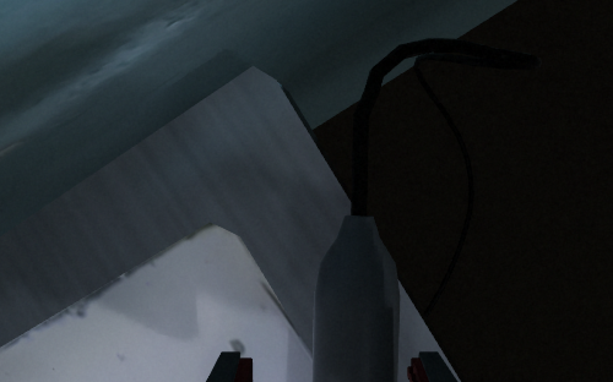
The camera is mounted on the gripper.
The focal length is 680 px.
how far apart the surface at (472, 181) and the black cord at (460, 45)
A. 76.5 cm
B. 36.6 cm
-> B
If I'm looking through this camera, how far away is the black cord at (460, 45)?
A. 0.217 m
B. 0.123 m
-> A
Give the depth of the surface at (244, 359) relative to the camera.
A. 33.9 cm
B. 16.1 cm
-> B
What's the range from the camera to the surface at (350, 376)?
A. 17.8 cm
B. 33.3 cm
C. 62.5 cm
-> A
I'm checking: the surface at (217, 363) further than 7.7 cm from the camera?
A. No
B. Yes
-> B
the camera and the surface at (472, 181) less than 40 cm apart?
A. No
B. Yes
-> A
